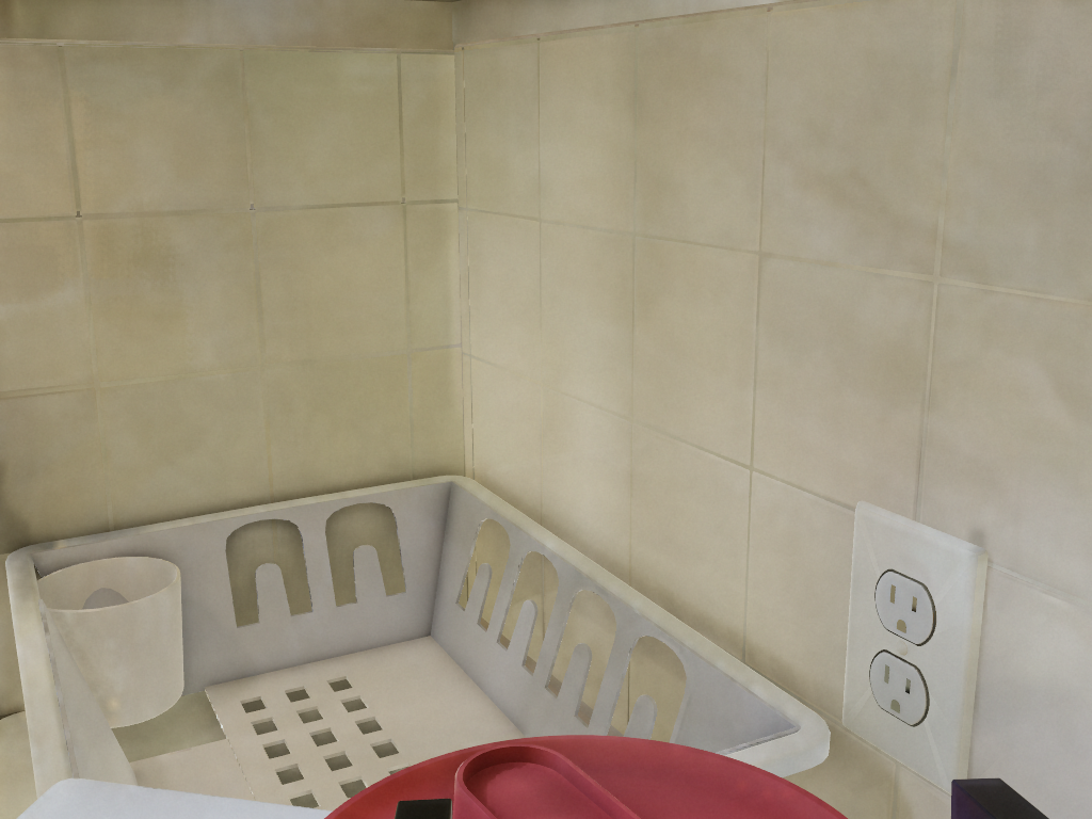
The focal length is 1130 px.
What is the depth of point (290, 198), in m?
0.787
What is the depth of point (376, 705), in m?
0.751
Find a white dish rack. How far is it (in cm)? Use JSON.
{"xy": [105, 623], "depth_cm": 67.6}
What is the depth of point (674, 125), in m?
0.603
